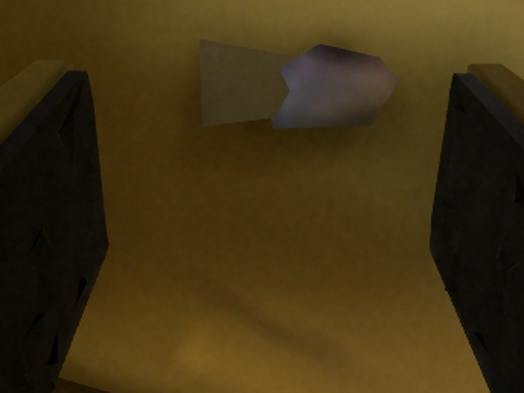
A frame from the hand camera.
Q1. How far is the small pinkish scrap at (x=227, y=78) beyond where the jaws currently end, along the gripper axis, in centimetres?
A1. 4.5

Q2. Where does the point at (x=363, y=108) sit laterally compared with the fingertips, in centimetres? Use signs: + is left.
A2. -1.8

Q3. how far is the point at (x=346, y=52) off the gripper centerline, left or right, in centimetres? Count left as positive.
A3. -1.5

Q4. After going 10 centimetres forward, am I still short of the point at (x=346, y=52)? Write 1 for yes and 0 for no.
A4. 0

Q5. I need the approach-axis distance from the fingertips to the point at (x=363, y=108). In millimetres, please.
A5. 42

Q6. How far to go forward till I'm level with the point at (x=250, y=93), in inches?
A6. 1.7

